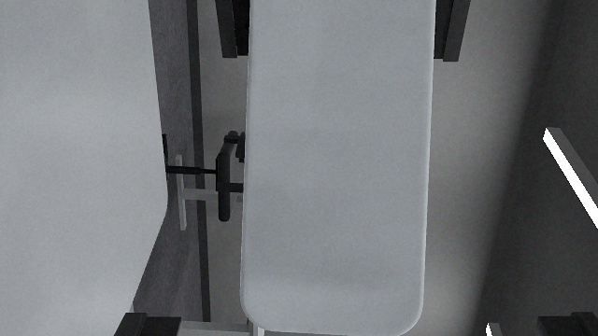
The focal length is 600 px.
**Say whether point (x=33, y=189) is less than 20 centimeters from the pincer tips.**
nope

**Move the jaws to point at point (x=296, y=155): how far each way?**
left by 1.4 centimeters and up by 2.5 centimeters

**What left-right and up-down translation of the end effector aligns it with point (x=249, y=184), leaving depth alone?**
left by 2.7 centimeters and up by 1.8 centimeters

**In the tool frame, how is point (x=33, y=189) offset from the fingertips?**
left by 22.8 centimeters, down by 13.3 centimeters and forward by 31.0 centimeters

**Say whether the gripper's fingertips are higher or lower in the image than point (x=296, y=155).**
lower

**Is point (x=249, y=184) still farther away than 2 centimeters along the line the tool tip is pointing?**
yep

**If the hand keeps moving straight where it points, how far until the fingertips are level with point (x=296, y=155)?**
3.7 centimeters

